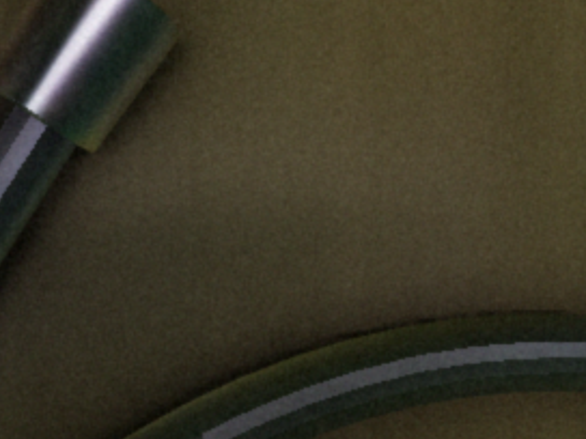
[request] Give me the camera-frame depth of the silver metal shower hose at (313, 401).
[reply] It's roughly 16cm from the lens.
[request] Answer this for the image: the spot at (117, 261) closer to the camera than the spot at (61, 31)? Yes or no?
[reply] no
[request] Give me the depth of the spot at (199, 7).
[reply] That's 17cm.
